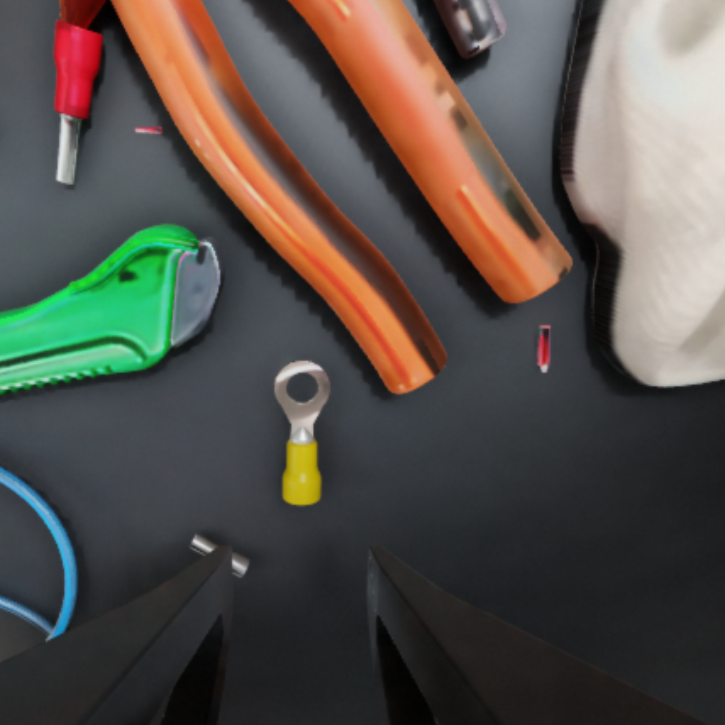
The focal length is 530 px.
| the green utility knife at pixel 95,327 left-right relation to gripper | Left. |
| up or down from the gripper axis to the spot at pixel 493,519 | Down. |
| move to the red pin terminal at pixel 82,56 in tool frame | Left: 5.2 centimeters / up: 11.2 centimeters / forward: 4.1 centimeters. |
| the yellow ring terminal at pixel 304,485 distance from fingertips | 4.8 centimeters. |
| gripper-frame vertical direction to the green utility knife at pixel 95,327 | Up. |
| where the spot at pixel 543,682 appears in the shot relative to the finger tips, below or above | Below. |
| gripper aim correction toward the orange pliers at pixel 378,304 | Right: 2.0 centimeters / up: 5.4 centimeters. |
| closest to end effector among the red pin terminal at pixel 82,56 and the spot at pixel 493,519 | The spot at pixel 493,519. |
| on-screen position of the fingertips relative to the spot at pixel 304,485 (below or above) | Below. |
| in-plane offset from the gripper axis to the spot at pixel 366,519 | Right: 2.2 centimeters / down: 2.4 centimeters. |
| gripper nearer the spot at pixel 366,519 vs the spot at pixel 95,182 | The spot at pixel 366,519. |
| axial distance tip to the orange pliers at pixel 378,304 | 3.5 centimeters. |
